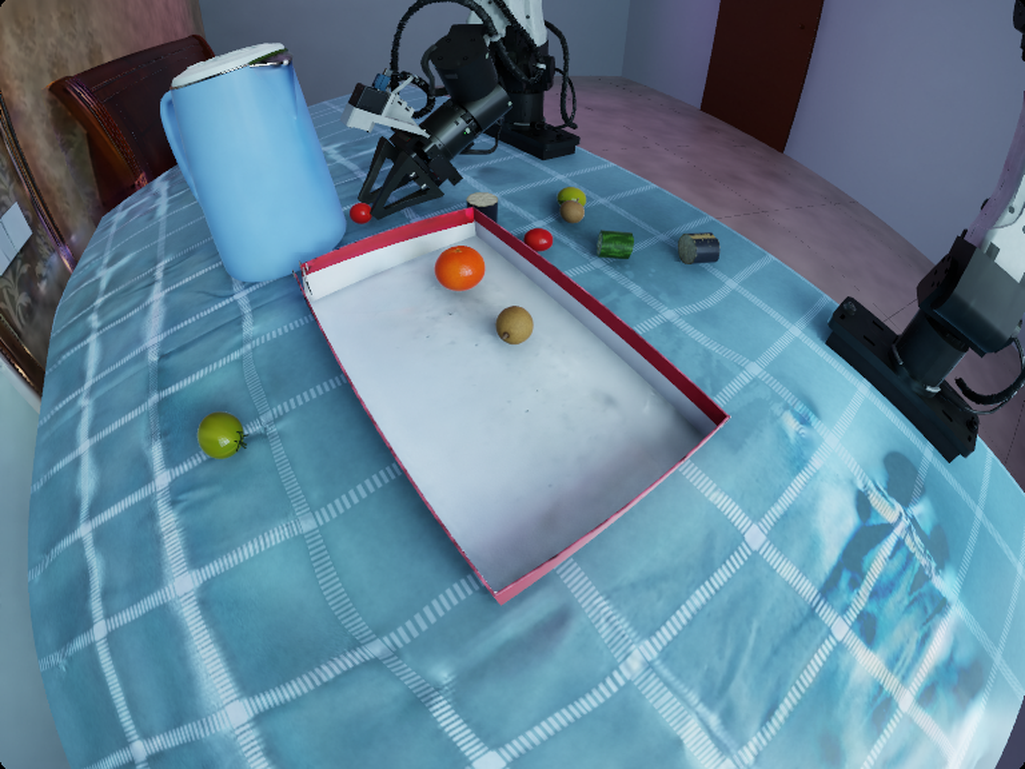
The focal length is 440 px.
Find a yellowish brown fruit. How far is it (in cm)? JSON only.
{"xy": [510, 330], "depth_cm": 31.2}
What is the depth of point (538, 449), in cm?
27.8
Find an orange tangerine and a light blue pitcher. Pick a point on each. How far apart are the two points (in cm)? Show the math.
Orange tangerine: pixel (454, 266), depth ≈ 34.5 cm
Light blue pitcher: pixel (283, 202), depth ≈ 34.5 cm
Offset across the image ≈ 18.1 cm
Depth offset = 34.5 − 34.5 = 0.0 cm
Distance = √(offset across the image² + depth offset²) = √(18.1² + 0.0²) = 18.1 cm
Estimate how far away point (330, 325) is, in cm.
34.8
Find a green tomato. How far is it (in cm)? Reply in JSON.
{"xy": [218, 427], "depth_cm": 24.7}
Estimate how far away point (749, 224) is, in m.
1.683
